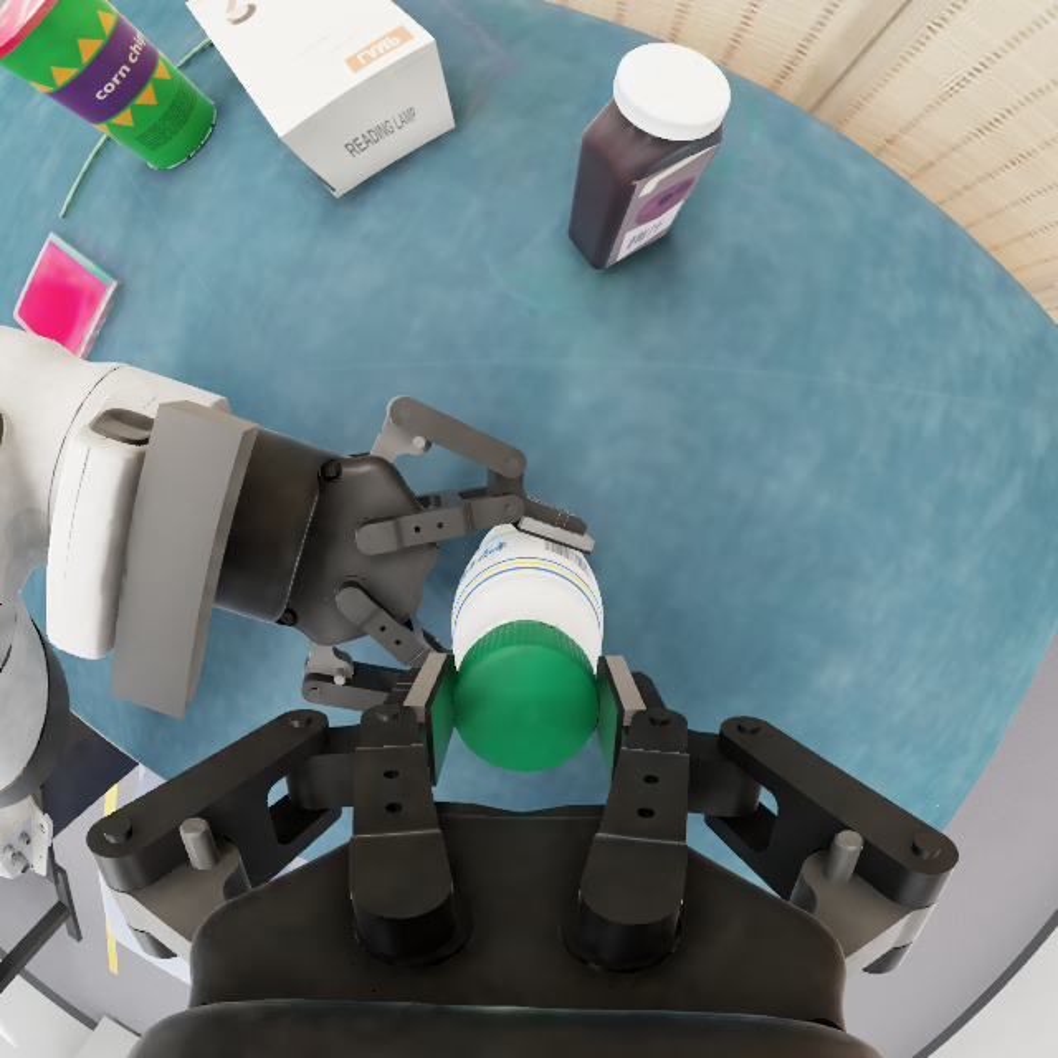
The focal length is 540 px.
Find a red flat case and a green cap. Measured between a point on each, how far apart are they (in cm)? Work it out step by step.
Red flat case: pixel (71, 280), depth ≈ 30.2 cm
Green cap: pixel (521, 681), depth ≈ 13.9 cm
Gap across the image ≈ 45.3 cm
Depth gap = 30.2 − 13.9 = 16.3 cm
Straight-line distance = √(gap across the image² + depth gap²) = √(45.3² + 16.3²) = 48.1 cm
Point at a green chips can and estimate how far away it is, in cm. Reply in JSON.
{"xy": [142, 104], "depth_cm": 21.7}
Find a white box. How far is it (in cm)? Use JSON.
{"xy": [328, 95], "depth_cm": 21.3}
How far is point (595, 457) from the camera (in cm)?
32.9
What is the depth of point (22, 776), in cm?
14.1
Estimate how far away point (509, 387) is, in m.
0.324
